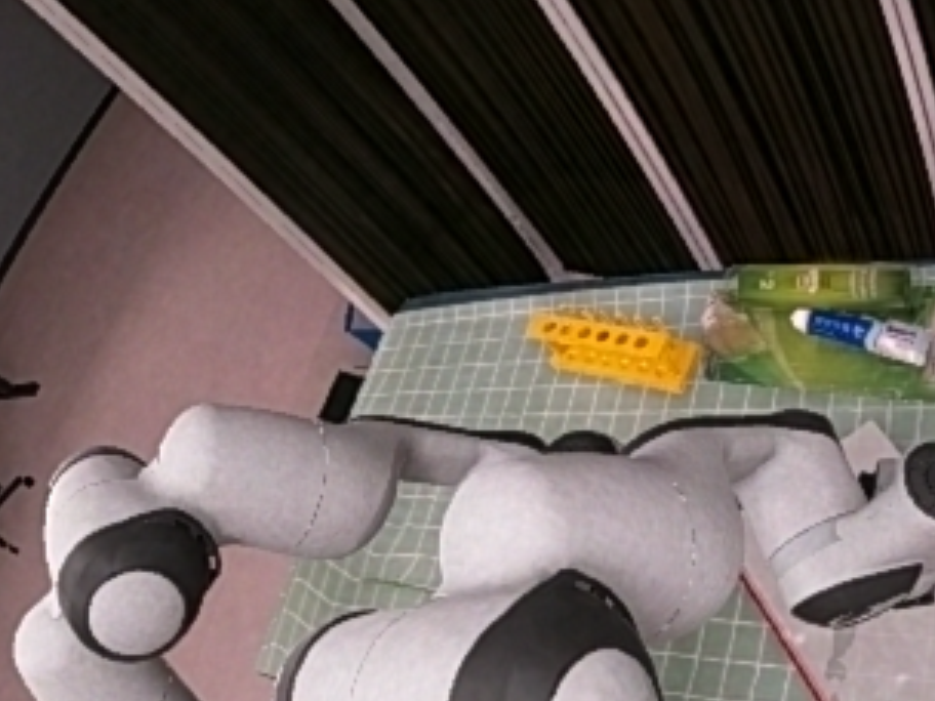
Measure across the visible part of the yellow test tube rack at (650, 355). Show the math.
True size: about 24.7 cm
Edge pixels: (529, 327), (697, 361)
Size in the image = sqrt((697 - 529)^2 + (361 - 327)^2) = 171 px
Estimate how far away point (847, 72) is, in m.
1.16
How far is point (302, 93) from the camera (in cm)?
151.1
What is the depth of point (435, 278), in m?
1.84
